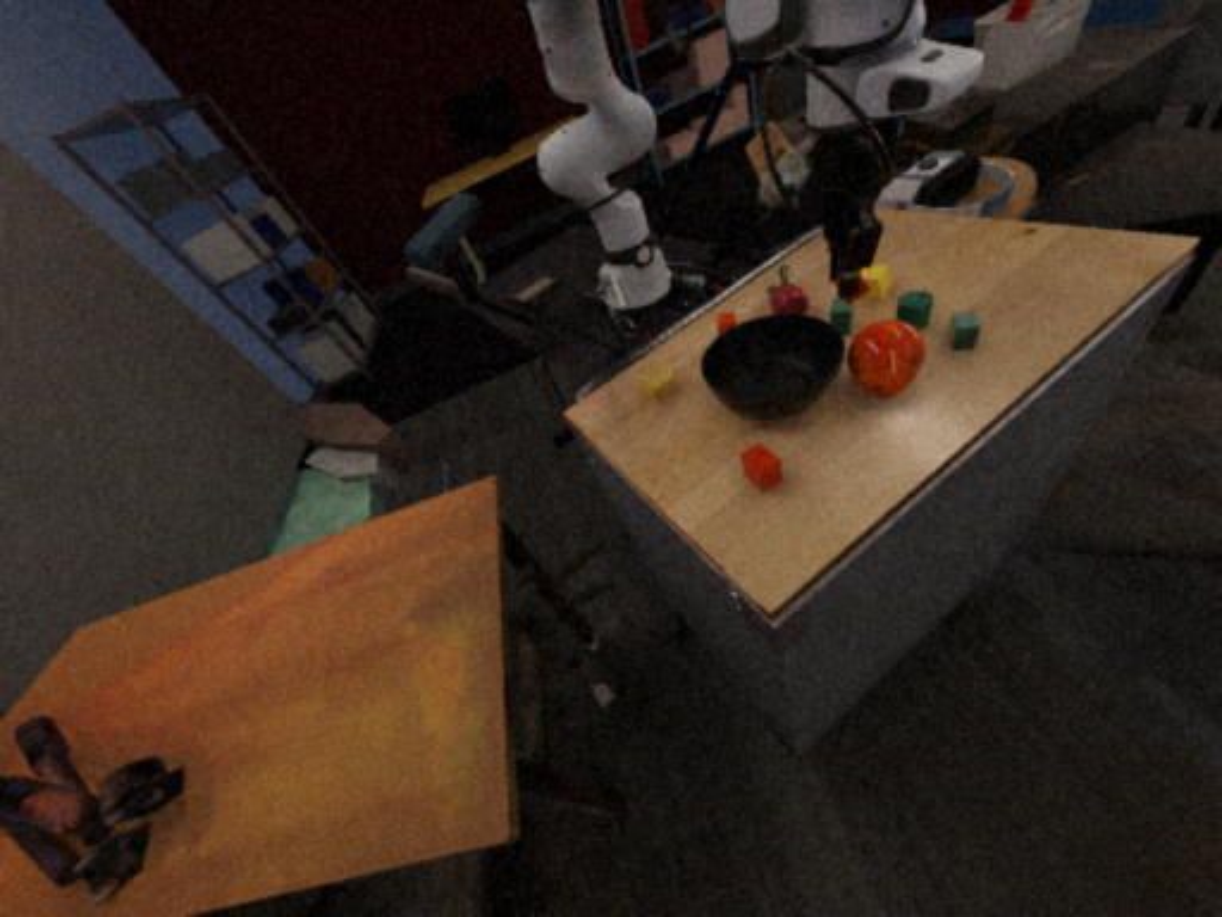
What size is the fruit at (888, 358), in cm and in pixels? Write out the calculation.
Actual span ≈ 7.8 cm
Edges: (861, 331), (911, 381)
Span in pixels = √((911 - 861)² + (381 - 331)²) = 71 px
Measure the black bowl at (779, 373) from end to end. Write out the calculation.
Actual span ≈ 16.9 cm
Edges: (701, 367), (839, 367)
Span in pixels = 839 - 701 = 138 px
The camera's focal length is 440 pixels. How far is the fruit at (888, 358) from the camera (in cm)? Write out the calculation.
Distance = focal length × actual span / span in pixels = 440 × 7.8 / 71 = 48.3 cm
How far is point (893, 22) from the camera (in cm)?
34.1
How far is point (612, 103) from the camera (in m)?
0.796
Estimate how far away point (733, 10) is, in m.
0.403
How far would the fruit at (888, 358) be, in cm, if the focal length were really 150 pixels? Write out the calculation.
Distance = focal length × actual span / span in pixels = 150 × 7.8 / 71 = 16.5 cm
